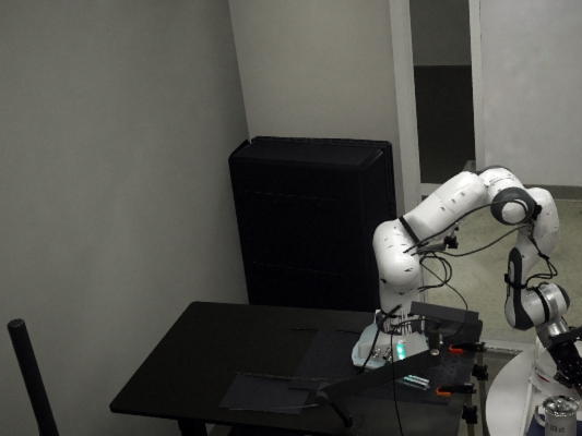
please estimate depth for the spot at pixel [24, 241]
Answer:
The camera is 8.5 ft from the spot at pixel [24, 241].
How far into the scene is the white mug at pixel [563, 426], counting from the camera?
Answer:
Approximately 7.4 ft.
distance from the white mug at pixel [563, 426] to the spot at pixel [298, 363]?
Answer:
Approximately 2.5 ft.
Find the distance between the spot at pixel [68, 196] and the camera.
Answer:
Close to 9.1 ft.
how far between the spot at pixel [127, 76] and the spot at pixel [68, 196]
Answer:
1.7 ft or so.
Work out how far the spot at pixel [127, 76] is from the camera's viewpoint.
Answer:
Roughly 10.0 ft from the viewpoint.
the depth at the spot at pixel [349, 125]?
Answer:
The camera is 12.3 ft from the spot at pixel [349, 125].
